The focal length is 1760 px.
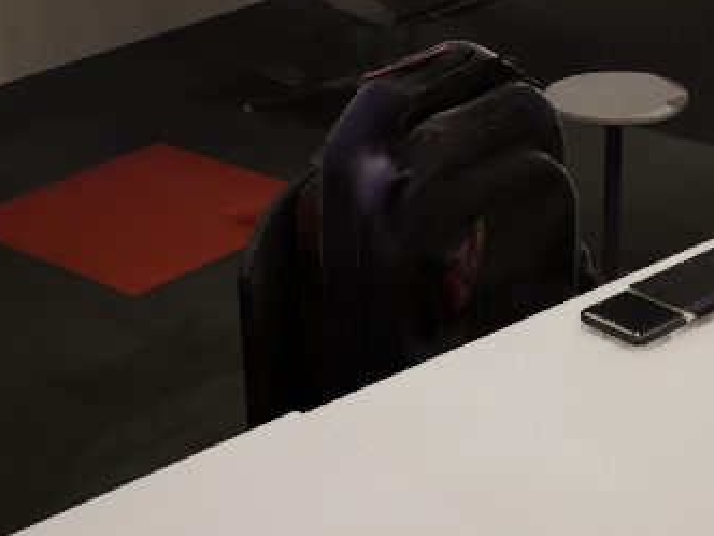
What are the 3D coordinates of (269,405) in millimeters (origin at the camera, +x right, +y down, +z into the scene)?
(-92, 146, 1878)

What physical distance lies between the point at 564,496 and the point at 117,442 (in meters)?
1.667

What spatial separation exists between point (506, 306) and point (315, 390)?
255 millimetres

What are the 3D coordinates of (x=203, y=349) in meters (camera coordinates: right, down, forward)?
(-0.285, 0.152, 3.291)

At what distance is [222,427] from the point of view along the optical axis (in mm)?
3024

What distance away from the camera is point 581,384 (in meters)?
1.601

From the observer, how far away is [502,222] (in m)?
1.755

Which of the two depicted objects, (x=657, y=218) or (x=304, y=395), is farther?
(x=657, y=218)

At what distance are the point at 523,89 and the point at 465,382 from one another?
0.354m

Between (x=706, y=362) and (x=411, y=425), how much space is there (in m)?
0.294

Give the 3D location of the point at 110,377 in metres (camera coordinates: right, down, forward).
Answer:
(-0.443, 0.198, 3.206)

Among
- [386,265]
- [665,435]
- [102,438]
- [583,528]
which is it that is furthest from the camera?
[102,438]

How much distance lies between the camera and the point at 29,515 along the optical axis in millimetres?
2799

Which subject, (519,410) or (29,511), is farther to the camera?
(29,511)

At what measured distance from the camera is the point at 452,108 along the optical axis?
1812 millimetres

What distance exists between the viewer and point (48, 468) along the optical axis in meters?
2.928

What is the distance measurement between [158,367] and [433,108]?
5.091ft

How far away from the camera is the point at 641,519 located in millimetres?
1397

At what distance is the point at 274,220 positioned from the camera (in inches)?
72.16

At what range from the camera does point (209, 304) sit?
3.466 metres

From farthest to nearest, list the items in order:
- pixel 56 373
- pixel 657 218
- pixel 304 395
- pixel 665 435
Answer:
pixel 657 218 > pixel 56 373 > pixel 304 395 > pixel 665 435

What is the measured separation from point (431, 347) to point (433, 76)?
281mm

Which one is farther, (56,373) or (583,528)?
(56,373)
